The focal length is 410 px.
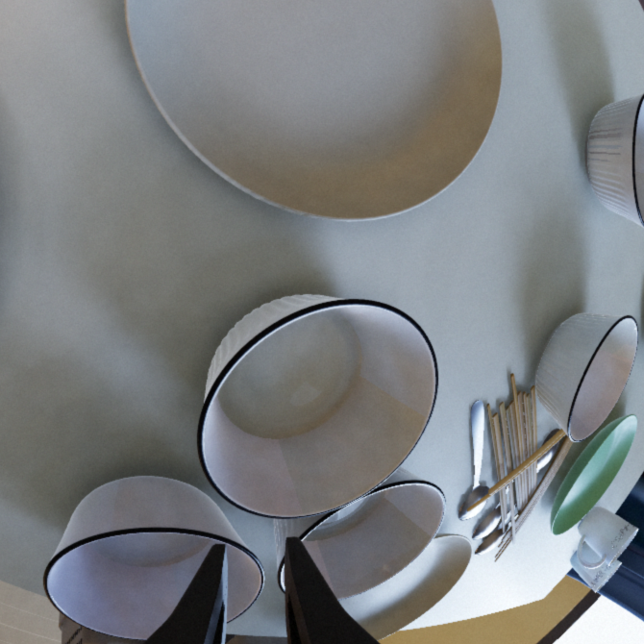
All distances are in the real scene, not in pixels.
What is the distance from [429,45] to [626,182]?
18.3cm

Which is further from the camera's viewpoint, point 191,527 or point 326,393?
point 326,393

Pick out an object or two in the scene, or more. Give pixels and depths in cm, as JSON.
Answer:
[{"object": "metal spoon", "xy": [475, 492], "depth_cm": 35.5}, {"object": "white bowl", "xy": [309, 386], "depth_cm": 22.8}]

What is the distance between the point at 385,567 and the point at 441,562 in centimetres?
16.3

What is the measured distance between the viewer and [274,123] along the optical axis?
0.170 metres

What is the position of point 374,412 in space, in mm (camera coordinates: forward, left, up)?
(224, -29, -50)

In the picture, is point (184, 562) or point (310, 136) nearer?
point (310, 136)

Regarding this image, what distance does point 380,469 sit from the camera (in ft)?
0.679

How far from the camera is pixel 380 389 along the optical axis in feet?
0.732

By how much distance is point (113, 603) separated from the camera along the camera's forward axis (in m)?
0.194

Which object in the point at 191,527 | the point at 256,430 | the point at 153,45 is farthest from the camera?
the point at 256,430

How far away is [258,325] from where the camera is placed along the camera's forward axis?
16.2 cm

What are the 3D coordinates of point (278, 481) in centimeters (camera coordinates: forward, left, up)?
(20.2, 2.0, -8.2)

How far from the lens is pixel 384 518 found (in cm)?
28.3

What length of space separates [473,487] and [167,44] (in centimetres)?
40.2

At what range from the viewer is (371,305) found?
161 millimetres

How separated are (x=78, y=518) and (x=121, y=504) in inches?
1.08

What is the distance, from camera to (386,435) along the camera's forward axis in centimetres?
21.4
